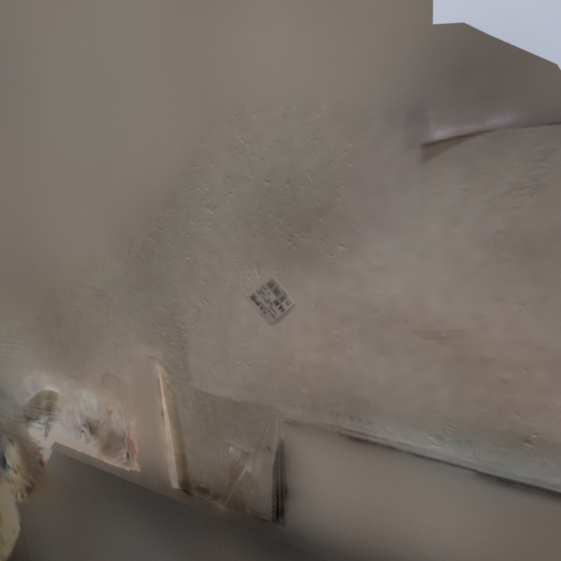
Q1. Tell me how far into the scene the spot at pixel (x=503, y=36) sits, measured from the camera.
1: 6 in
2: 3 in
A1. 1: 6 in

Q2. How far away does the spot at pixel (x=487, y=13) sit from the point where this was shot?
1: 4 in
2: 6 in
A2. 2: 6 in

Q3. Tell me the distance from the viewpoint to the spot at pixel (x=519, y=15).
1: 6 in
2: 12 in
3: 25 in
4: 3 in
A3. 1: 6 in

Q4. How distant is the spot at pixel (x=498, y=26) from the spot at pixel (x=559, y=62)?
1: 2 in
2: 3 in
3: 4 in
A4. 1: 2 in

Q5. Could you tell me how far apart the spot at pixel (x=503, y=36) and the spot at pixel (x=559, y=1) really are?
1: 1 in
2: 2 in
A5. 1: 1 in

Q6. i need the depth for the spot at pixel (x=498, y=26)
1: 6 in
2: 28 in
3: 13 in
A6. 1: 6 in

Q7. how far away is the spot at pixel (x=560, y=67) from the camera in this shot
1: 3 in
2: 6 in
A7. 2: 6 in

